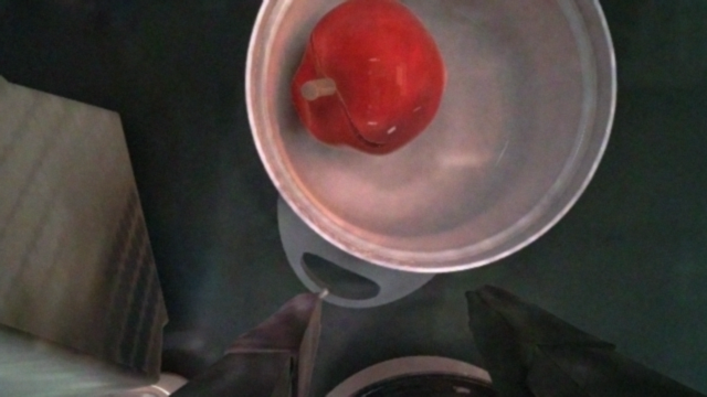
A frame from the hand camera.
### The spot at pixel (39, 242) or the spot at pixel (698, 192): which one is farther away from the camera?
the spot at pixel (698, 192)

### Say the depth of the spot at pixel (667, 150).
8.1 in

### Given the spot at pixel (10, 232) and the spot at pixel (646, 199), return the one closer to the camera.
the spot at pixel (10, 232)

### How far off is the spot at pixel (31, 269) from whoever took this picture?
4.6 in

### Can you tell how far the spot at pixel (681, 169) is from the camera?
8.1 in

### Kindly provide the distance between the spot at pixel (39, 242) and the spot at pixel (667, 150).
9.5 in

